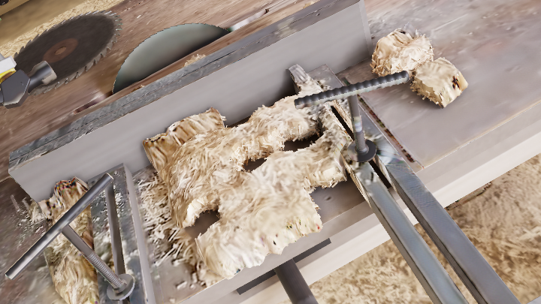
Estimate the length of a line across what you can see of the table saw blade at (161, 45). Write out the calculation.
Actual size ≈ 5.9 cm
Endpoints: (155, 33), (171, 63)
Size in pixels = √((171 - 155)² + (63 - 33)²) = 34 px
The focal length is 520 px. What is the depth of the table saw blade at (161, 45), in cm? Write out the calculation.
Depth = focal length × actual size / size in pixels = 520 × 5.9 / 34 = 90.2 cm
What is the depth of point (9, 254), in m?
0.686
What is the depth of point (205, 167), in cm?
62.5
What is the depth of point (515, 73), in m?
0.608
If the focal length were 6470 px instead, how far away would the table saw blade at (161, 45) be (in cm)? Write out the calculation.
Depth = focal length × actual size / size in pixels = 6470 × 5.9 / 34 = 1122.7 cm
